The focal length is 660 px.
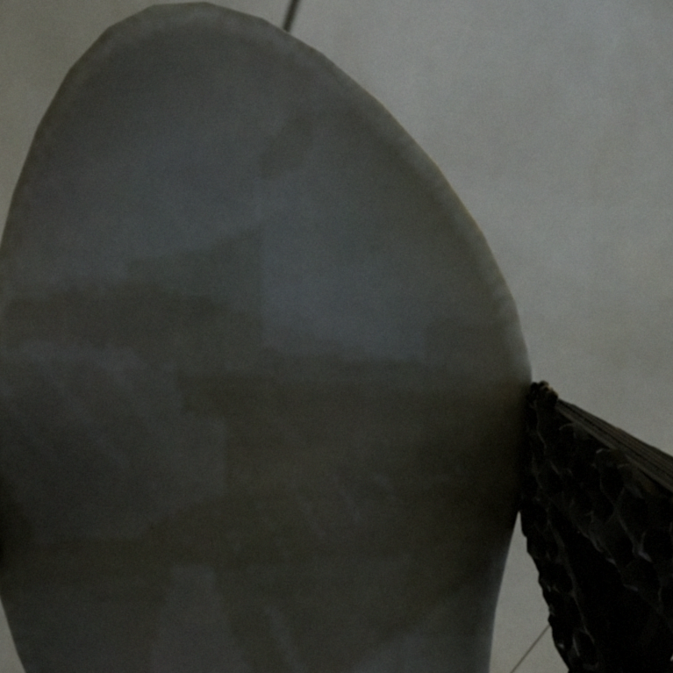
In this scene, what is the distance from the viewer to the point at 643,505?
0.244 feet

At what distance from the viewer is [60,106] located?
81 mm

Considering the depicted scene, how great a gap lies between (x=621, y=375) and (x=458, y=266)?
0.283 metres

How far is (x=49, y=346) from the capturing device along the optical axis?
8.9 cm

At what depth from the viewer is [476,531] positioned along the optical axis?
0.339 ft

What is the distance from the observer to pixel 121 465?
94 mm

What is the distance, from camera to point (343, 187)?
0.286ft

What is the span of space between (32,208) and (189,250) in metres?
0.021

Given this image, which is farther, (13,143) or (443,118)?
(443,118)

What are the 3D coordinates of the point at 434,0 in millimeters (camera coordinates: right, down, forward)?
(32, -111, 214)

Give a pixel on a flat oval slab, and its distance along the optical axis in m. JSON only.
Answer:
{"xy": [311, 419], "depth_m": 0.096}

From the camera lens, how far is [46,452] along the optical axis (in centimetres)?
9.3

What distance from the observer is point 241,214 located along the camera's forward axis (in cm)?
8.7

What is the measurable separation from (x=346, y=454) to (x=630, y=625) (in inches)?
1.61

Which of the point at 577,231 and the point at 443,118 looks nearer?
the point at 443,118

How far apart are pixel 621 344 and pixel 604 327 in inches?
0.67

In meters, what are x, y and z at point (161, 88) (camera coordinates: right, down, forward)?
(-0.022, -0.032, 0.081)
